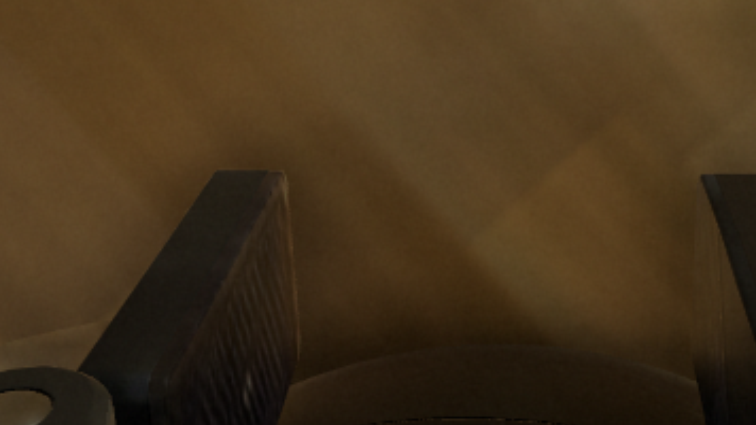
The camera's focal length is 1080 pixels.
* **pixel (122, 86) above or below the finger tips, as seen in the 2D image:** above
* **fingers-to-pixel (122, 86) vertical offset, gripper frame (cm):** 0.9 up
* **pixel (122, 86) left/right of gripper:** left
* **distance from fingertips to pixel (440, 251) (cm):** 2.3
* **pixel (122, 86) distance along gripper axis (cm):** 2.9
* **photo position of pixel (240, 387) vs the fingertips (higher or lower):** lower
